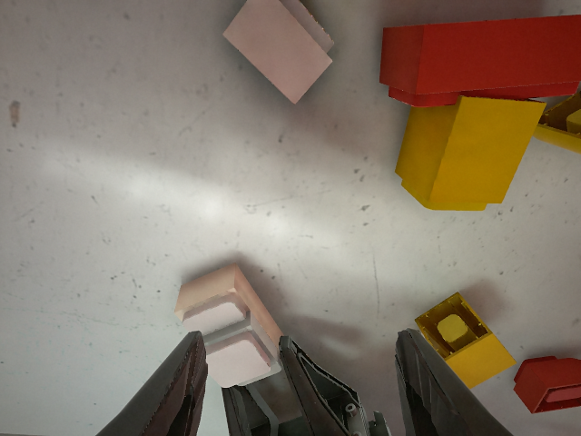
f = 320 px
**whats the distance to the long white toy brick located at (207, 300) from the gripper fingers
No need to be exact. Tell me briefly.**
0.06 meters from the fingertips.

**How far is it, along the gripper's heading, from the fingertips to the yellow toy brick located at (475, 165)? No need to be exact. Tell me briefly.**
0.05 meters in the pointing direction.

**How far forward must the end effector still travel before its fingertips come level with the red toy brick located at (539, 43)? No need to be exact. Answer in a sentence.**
I'd say 0.05 meters.

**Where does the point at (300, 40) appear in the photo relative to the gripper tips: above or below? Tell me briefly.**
The point at (300, 40) appears above the gripper tips in the photo.

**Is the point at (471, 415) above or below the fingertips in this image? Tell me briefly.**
The point at (471, 415) appears below the fingertips in the image.

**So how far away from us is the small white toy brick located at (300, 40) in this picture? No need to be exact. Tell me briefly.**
0.10 meters or so.

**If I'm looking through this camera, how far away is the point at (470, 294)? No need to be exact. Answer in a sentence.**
I'd estimate 0.20 meters.

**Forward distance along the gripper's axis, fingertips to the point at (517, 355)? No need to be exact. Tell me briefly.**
About 0.08 meters along the axis.

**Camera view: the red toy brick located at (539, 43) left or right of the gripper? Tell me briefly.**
Should be right.

